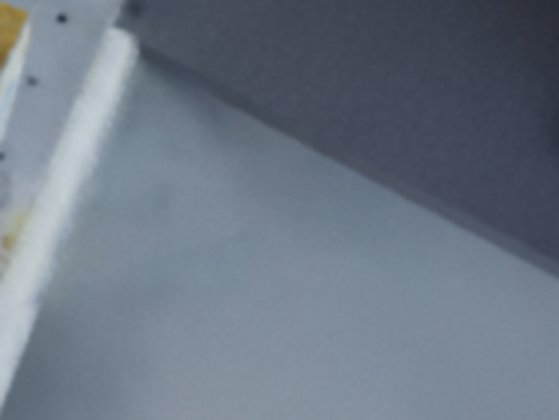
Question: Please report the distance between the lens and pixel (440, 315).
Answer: 1.29 m

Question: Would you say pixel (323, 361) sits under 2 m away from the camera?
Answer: yes

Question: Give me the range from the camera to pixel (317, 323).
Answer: 1.23 m

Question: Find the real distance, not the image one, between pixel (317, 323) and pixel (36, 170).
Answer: 0.28 m

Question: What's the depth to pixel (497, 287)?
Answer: 1.33 m

